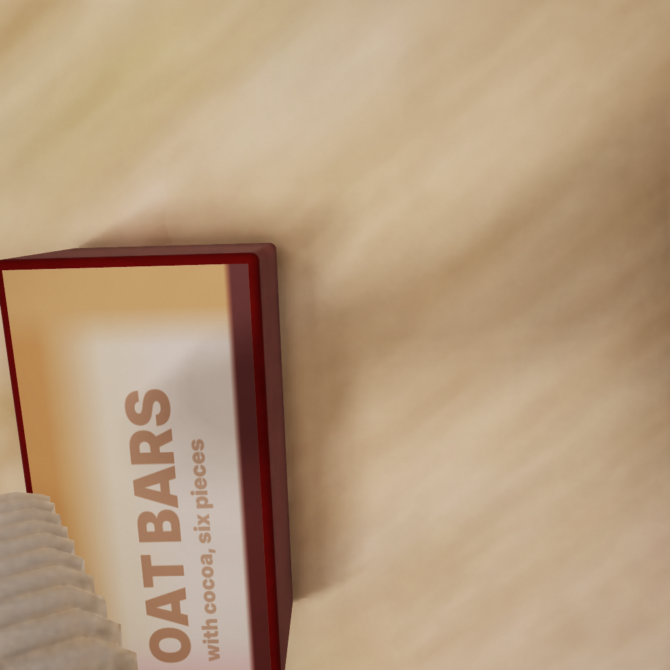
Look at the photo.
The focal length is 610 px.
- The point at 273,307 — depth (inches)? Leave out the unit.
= 6.5
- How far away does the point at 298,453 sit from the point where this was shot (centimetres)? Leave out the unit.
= 19.2
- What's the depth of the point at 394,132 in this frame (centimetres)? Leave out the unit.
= 17.3
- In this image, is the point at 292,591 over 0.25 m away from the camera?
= No.
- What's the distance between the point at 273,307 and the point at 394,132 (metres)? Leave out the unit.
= 0.060
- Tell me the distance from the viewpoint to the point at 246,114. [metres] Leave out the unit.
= 0.172
